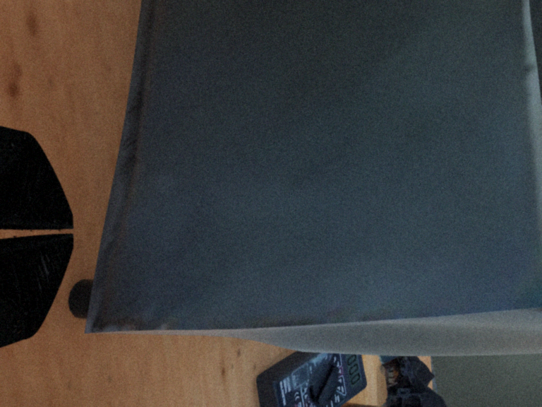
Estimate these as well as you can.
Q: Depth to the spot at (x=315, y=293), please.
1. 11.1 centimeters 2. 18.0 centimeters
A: 2
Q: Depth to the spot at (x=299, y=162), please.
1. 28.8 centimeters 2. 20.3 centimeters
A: 2
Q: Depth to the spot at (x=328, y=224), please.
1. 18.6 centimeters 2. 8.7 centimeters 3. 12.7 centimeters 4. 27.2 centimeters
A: 1
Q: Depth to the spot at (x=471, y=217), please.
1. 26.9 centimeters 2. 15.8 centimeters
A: 2
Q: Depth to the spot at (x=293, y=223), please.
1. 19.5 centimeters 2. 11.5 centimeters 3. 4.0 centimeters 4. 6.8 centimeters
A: 1
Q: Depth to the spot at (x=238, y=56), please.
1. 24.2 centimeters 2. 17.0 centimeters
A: 1
